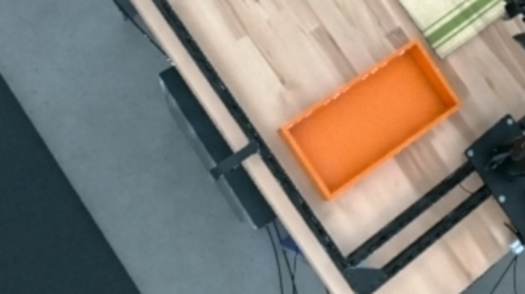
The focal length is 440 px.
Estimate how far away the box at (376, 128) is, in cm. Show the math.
Real size ≈ 15.2 cm
Opposite edges: (346, 84), (394, 155)
Size in the image = sqrt((394 - 346)^2 + (155 - 84)^2) = 86 px
Depth = focal length * real size / size in the image = 440 * 15.2 / 86 = 77.8 cm
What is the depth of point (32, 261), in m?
1.451
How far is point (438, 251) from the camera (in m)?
0.822
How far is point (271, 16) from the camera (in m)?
0.826
